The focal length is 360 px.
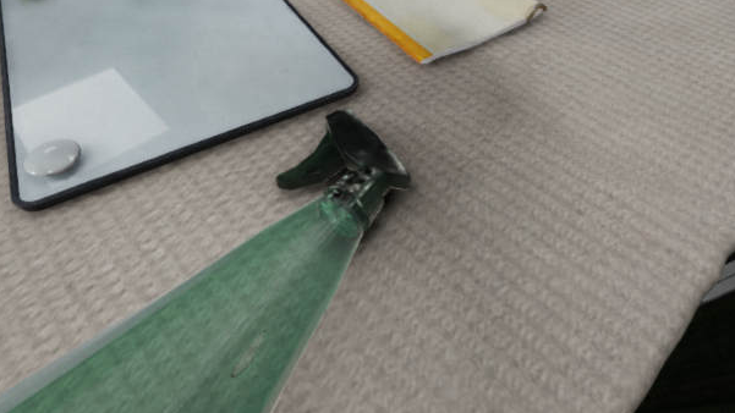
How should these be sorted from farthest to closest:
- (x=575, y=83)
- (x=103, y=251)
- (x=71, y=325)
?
(x=575, y=83)
(x=103, y=251)
(x=71, y=325)

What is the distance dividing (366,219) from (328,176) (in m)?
0.05

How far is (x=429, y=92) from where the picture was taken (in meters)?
0.28

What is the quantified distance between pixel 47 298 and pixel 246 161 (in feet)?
0.40

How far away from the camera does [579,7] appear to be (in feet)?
1.16

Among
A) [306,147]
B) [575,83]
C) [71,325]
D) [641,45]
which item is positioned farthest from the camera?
[641,45]

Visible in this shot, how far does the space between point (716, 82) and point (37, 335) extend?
1.591 ft

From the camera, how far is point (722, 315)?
0.53m

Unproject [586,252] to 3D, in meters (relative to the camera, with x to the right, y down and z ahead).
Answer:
(0.124, 0.026, 0.200)

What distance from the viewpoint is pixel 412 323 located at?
0.18 m

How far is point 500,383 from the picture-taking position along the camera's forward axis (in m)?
0.16

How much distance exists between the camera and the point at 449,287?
0.616 ft

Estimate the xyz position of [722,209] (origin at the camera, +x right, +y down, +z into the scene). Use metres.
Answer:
(0.220, 0.002, 0.217)

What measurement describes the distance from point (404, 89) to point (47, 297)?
0.824 ft

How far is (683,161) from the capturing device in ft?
0.78

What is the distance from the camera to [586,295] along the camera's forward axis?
0.610 feet

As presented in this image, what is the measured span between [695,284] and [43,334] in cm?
33.1

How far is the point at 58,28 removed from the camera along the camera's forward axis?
31.0 centimetres

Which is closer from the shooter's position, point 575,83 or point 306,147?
point 306,147

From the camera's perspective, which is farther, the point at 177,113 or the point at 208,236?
the point at 177,113

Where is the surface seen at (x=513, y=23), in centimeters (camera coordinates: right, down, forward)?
(13.1, -16.4, 31.8)

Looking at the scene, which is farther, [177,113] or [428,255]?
[177,113]

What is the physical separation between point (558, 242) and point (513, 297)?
47 millimetres
